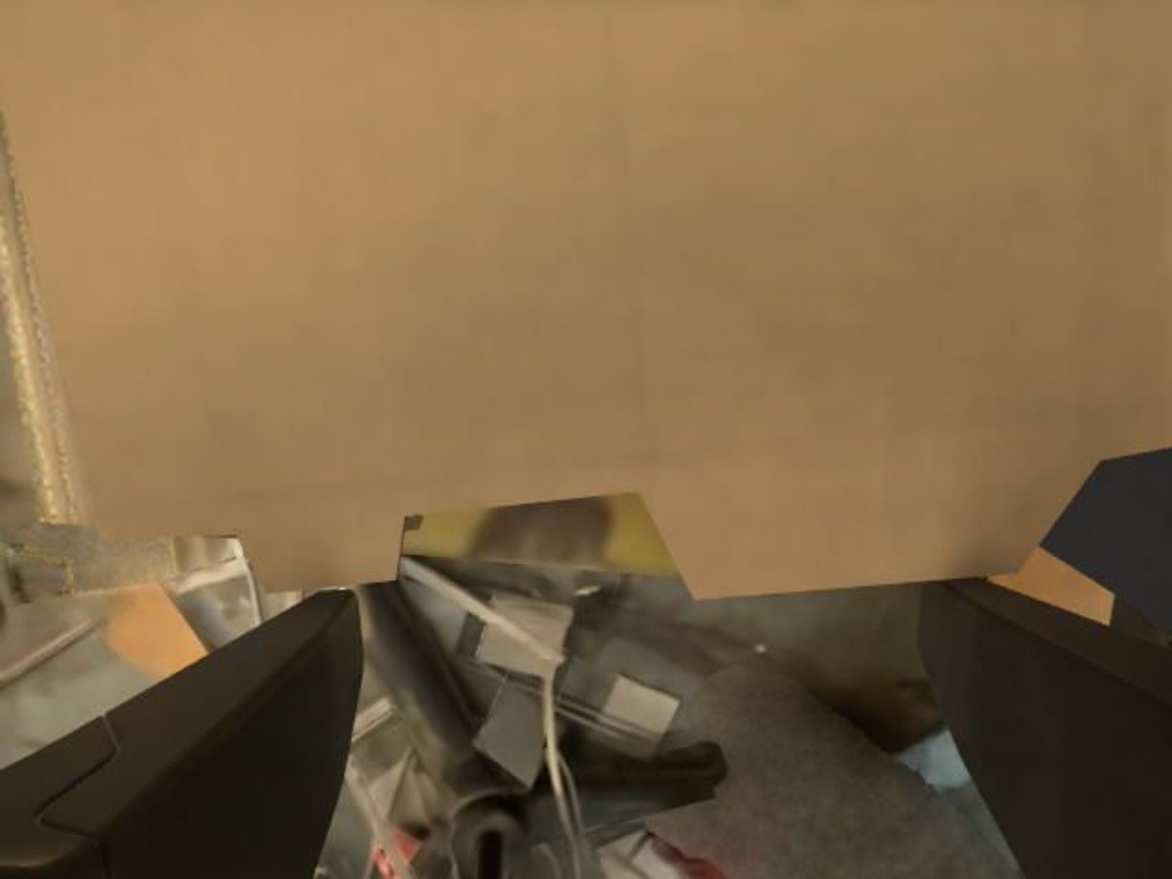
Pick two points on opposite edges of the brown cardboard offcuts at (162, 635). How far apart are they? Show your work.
Actual size ≈ 6.9 cm
Opposite edges: (129, 661), (184, 618)
Size in pixels = √((184 − 129)² + (661 − 618)²) = 70 px
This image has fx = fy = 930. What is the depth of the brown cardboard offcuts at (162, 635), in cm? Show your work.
Depth = focal length × actual size ÷ size in pixels = 930 × 6.9 ÷ 70 = 91.7 cm
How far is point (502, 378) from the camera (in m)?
0.096
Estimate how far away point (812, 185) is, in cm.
9.3
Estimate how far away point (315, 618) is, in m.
0.095
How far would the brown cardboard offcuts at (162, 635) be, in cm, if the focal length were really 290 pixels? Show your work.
Depth = focal length × actual size ÷ size in pixels = 290 × 6.9 ÷ 70 = 28.6 cm
